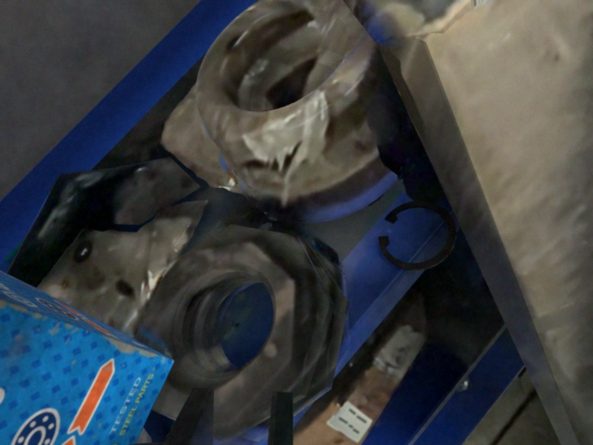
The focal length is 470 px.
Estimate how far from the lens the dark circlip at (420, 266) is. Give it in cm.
27.1 cm.
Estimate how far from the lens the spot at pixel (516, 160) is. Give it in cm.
23.0 cm.
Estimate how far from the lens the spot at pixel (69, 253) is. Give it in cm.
34.7 cm.
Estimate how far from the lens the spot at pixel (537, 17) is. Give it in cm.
19.4 cm.
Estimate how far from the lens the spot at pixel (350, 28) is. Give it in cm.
26.5 cm.
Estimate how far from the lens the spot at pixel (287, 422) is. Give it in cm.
13.0 cm.
